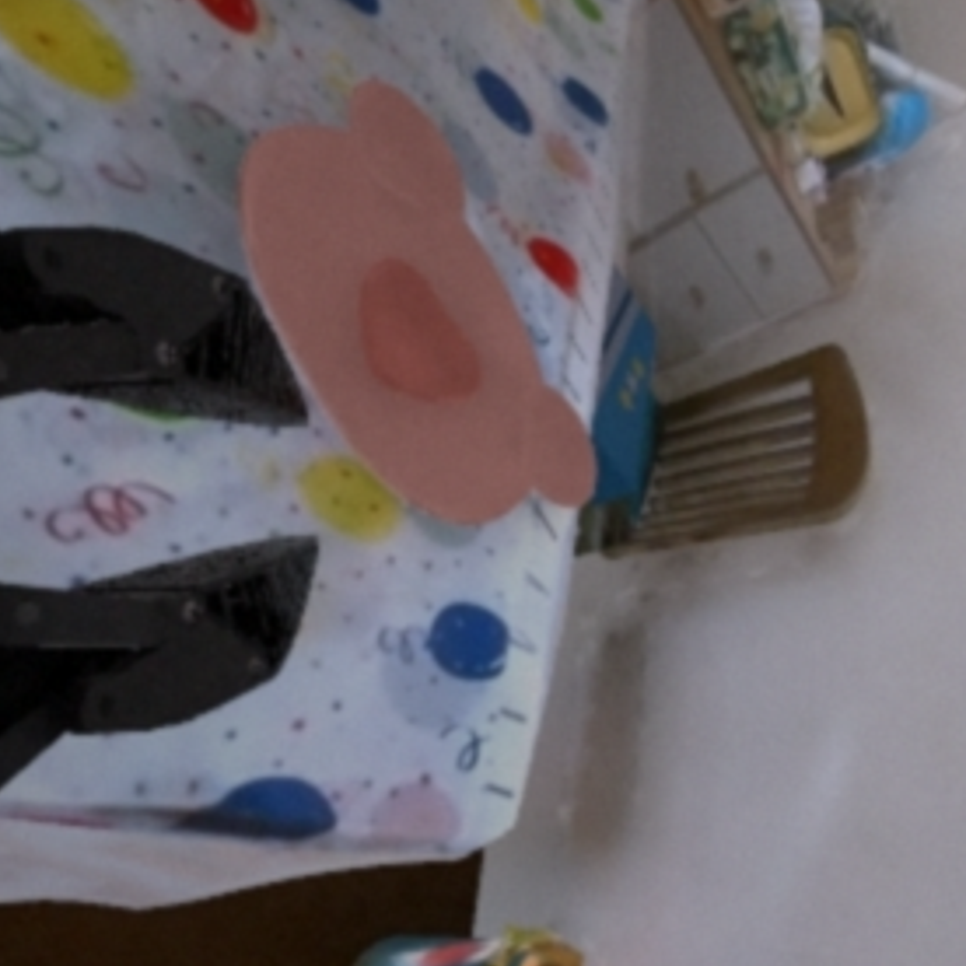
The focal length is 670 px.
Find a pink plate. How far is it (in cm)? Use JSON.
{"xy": [505, 446], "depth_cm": 37.3}
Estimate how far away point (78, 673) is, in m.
0.10
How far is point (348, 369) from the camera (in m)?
0.31
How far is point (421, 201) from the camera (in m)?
0.36
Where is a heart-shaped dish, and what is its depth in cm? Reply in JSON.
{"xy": [400, 323], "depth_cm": 33.7}
